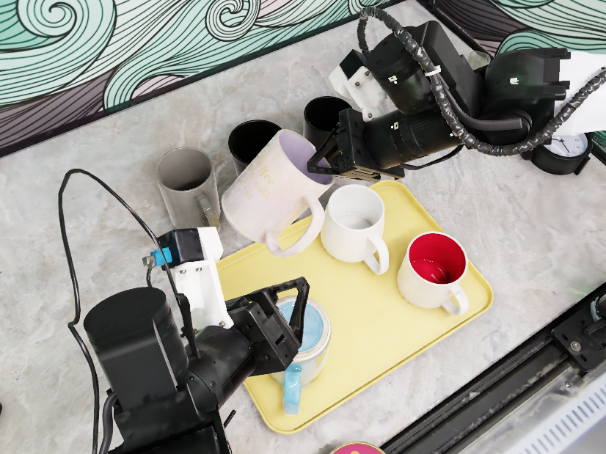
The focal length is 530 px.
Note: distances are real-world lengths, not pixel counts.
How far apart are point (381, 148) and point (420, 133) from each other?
0.047 metres

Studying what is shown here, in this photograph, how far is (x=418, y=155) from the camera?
1.833 ft

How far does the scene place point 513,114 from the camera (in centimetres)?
45.8

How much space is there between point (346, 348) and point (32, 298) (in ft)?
1.469

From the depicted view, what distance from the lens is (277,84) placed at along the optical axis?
1006 mm

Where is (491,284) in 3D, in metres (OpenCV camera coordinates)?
(0.284, 0.087, 0.793)

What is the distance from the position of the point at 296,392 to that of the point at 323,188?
234 millimetres

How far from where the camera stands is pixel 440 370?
28.38 inches

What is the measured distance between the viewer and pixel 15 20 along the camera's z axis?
31.29 inches

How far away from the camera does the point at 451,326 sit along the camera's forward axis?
75.2 cm

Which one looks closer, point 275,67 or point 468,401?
point 468,401

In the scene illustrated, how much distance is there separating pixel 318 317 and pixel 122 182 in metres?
0.430

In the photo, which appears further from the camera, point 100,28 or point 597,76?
point 100,28

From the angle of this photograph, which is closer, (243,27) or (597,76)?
(597,76)

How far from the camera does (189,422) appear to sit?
1.216ft

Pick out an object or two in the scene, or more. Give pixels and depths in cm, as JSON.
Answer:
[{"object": "pink mug", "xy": [272, 183], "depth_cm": 59.1}, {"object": "grey mug", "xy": [191, 196], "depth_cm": 74.0}, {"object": "white mug", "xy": [359, 210], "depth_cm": 82.8}]

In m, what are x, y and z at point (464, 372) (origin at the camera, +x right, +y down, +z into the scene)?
(0.221, 0.199, 0.720)

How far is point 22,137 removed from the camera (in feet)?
3.074
